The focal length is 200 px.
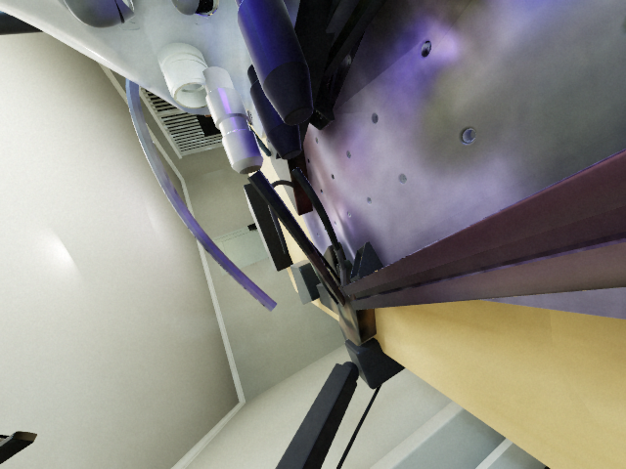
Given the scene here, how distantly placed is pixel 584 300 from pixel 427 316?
0.334 ft

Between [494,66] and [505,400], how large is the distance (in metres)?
0.173

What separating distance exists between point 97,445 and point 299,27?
2.153 metres

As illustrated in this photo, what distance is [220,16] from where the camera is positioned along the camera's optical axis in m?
0.095

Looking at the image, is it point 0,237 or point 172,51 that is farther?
point 0,237

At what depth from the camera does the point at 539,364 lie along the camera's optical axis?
0.321ft

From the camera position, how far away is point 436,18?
0.077m

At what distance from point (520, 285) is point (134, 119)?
235mm

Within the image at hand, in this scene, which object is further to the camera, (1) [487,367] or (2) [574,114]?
(1) [487,367]

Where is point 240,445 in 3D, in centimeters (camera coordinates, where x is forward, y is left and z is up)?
(152.3, 54.2, -156.7)

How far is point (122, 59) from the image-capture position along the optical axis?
98 millimetres

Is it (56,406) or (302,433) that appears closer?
(302,433)

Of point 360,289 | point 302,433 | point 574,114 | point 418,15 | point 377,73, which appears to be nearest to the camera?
point 574,114

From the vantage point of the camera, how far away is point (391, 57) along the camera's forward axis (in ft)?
0.324

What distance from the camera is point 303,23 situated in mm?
91

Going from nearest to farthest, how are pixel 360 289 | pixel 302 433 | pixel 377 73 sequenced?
pixel 377 73
pixel 360 289
pixel 302 433

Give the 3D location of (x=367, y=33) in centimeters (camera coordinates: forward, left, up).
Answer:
(10.6, -2.8, 10.4)

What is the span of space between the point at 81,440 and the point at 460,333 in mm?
2029

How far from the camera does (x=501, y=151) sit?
73 mm

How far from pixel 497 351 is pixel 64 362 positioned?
6.682ft

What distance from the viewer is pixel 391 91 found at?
0.346ft

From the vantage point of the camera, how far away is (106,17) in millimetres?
67

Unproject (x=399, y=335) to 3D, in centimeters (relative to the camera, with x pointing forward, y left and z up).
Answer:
(21.4, -9.1, -10.6)
